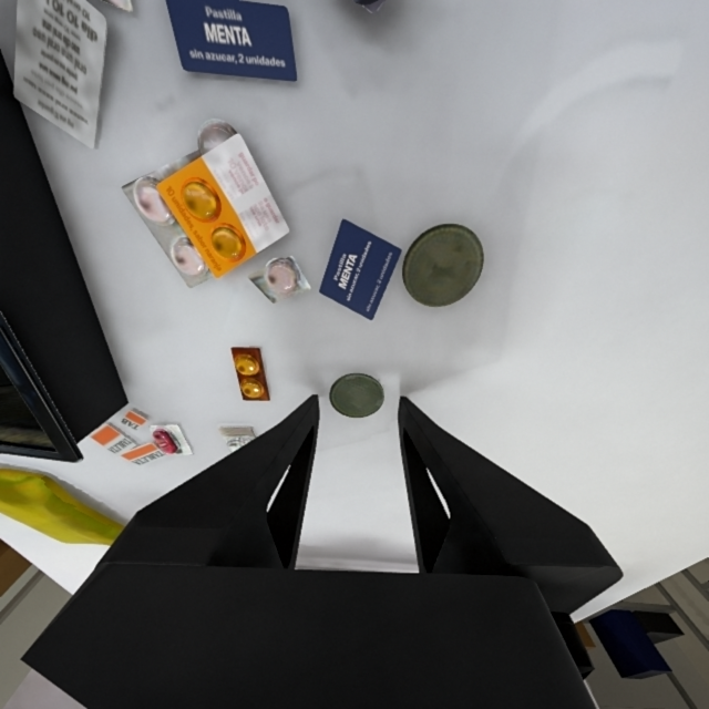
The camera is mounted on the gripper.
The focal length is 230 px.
Give the distance from the end effector fingertips to the dark green disc located at (347, 399).
-> 0.8 cm
Relative to my gripper, is the blue pill pack located at (269, 55) on the left or the right?
a) left
b) right
-> a)
What forward distance along the tool axis separates the fingertips from the blue pill pack located at (269, 55)?
-> 0.7 cm
what's the in-plane offset to the spot at (184, 64) from the tool tip's line
a) left by 5.0 cm, up by 11.7 cm
b) right by 5.0 cm, up by 11.7 cm
c) right by 5.0 cm, down by 11.7 cm
d) left by 5.0 cm, down by 11.7 cm
-> a)
The spot at (106, 347) sits on which side of the fingers, left or right?
a) right
b) left
-> b)
Distance between end-effector fingertips and the spot at (362, 234)?
a) 7.6 cm
b) 11.0 cm
-> a)
